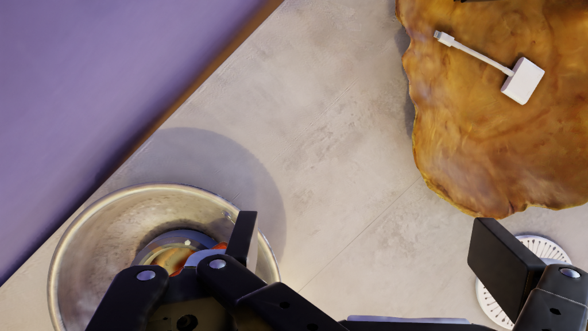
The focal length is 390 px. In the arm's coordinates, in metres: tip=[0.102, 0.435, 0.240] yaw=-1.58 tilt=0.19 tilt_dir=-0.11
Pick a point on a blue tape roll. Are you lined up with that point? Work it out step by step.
Blue tape roll: at (170, 241)
Spot straight below the gripper: (315, 162)
Error right in the picture ≈ -0.139 m
Error up in the picture ≈ -0.077 m
Picture right, in the arm's axes = (cos(yaw), sin(yaw)) = (cos(-1.58), sin(-1.58)) = (-0.009, -1.000)
Picture up, in the arm's axes = (-sin(yaw), cos(yaw)) = (1.000, -0.009)
Move = error right × picture right + error up × picture up = -0.139 × (-0.009, -1.000) + (-0.077) × (1.000, -0.009) = (-0.076, 0.140) m
New position = tip + move = (0.102, 0.435) + (-0.076, 0.140) = (0.026, 0.575) m
Distance to move = √((-0.076)² + 0.140²) = 0.159 m
Lined up (within 0.02 m)? 0.159 ≥ 0.02, so no
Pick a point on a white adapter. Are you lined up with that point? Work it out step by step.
White adapter: at (525, 84)
Spot straight below the gripper: (315, 162)
Error right in the picture ≈ 0.196 m
Error up in the picture ≈ 0.084 m
Picture right, in the arm's axes = (cos(yaw), sin(yaw)) = (cos(-1.58), sin(-1.58)) = (-0.009, -1.000)
Picture up, in the arm's axes = (-sin(yaw), cos(yaw)) = (1.000, -0.009)
Move = error right × picture right + error up × picture up = 0.196 × (-0.009, -1.000) + 0.084 × (1.000, -0.009) = (0.082, -0.197) m
New position = tip + move = (0.102, 0.435) + (0.082, -0.197) = (0.184, 0.238) m
Distance to move = √(0.082² + (-0.197)²) = 0.213 m
Lined up (within 0.02 m)? 0.213 ≥ 0.02, so no
